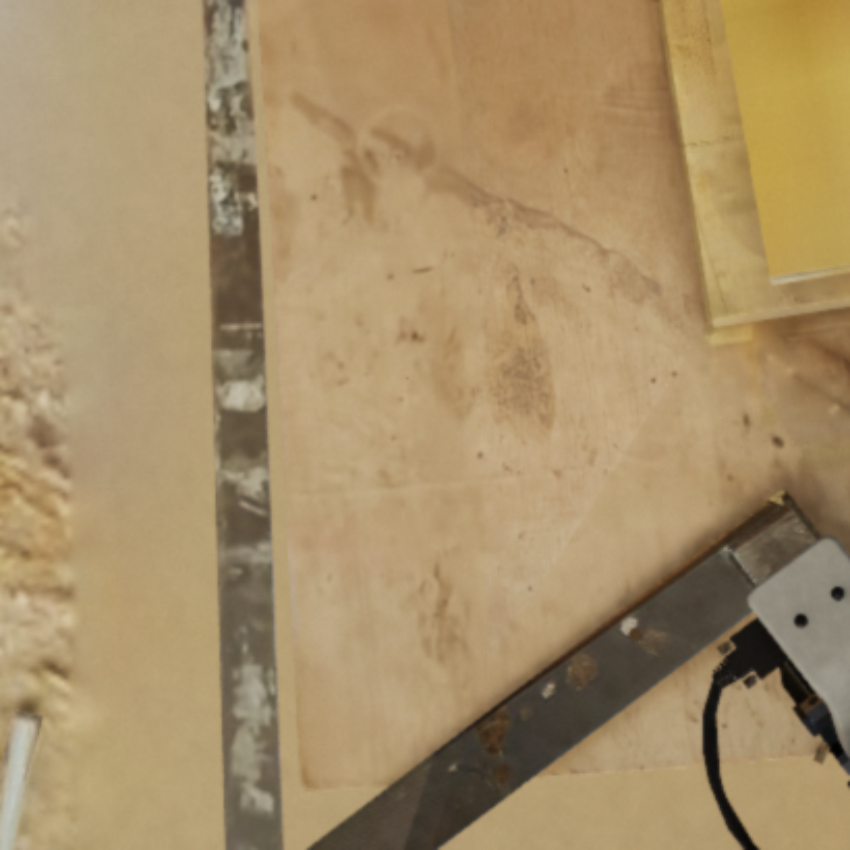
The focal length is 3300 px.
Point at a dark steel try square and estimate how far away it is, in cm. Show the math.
Location: (716, 593)
Endpoints: (546, 667), (594, 731)
Apparent span = sqrt((594 - 546)^2 + (731 - 667)^2) = 80 px
True span ≈ 3.7 cm
Depth = focal length * true span / apparent span = 3300 * 3.7 / 80 = 152.6 cm
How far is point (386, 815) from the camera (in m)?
1.566
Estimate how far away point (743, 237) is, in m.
1.546
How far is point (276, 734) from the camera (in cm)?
158.8
